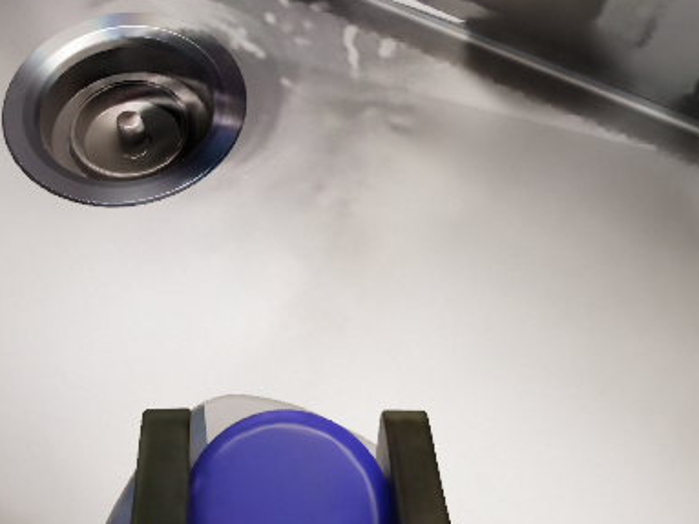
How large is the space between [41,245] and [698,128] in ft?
0.972

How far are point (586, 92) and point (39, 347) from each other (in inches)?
10.69

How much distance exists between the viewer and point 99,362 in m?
0.345

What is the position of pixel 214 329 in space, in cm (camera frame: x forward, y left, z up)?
(35.6, 5.5, -2.7)

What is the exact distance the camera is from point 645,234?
1.282 ft

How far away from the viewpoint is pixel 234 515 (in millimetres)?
122

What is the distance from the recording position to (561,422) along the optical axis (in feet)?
1.141

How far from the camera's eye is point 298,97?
0.416 m

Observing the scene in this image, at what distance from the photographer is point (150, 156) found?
17.04 inches

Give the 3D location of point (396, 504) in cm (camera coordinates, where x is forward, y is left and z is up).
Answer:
(12.0, -0.6, -3.2)

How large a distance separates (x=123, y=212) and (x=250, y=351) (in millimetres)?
87

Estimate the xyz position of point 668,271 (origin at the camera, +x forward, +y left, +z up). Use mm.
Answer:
(383, -130, -3)

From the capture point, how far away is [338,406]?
0.345m

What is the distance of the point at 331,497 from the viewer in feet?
0.411

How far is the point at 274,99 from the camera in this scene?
1.362 ft
